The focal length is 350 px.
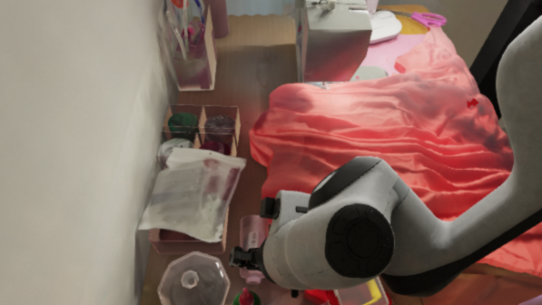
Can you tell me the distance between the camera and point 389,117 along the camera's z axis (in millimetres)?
744

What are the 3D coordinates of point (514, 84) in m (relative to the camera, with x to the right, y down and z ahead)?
(0.205, -0.057, 0.300)

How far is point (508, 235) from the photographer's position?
348 millimetres

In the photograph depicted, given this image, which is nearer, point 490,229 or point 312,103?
point 490,229

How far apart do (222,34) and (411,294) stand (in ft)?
3.005

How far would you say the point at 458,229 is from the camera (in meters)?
0.388

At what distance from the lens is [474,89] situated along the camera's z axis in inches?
35.82

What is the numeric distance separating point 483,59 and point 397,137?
31.89 inches

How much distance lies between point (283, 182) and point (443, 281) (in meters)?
0.333

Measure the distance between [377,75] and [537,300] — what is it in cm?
52.9

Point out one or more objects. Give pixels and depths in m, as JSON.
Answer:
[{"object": "sewing machine", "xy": [347, 33], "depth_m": 0.628}, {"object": "white packet", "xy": [199, 215], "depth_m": 0.620}, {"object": "clear organiser", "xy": [201, 55], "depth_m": 0.860}, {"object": "octagonal container lid", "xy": [185, 277], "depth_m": 0.549}]

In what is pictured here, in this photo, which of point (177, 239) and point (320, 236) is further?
point (177, 239)

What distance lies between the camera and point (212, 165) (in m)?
0.683

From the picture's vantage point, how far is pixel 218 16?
40.63 inches

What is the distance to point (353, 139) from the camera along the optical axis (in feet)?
2.333

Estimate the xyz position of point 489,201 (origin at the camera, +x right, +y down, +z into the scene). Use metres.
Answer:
(0.230, 0.051, 0.373)

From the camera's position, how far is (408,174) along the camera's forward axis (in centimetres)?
66.3

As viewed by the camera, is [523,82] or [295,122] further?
[295,122]
